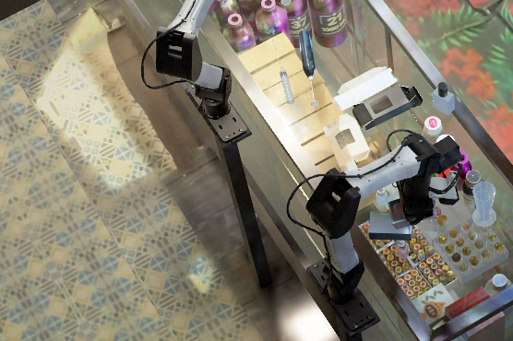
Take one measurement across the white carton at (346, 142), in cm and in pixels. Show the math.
Actual size ≈ 8.5 cm
Edges: (332, 149), (363, 135)
Apparent size = √((363 − 332)² + (149 − 135)²) = 34 px
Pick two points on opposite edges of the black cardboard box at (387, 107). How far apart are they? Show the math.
Actual size ≈ 6.8 cm
Edges: (381, 93), (392, 117)
Apparent size = √((392 − 381)² + (117 − 93)²) = 26 px
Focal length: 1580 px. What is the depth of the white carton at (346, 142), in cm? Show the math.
Depth = focal length × actual size ÷ apparent size = 1580 × 8.5 ÷ 34 = 395.0 cm
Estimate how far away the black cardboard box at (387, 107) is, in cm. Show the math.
Depth = focal length × actual size ÷ apparent size = 1580 × 6.8 ÷ 26 = 413.2 cm
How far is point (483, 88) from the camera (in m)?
5.10
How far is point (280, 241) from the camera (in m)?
4.81
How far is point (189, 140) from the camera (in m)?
5.13
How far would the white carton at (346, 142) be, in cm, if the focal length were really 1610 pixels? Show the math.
Depth = focal length × actual size ÷ apparent size = 1610 × 8.5 ÷ 34 = 402.5 cm
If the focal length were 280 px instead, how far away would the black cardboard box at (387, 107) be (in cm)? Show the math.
Depth = focal length × actual size ÷ apparent size = 280 × 6.8 ÷ 26 = 73.2 cm
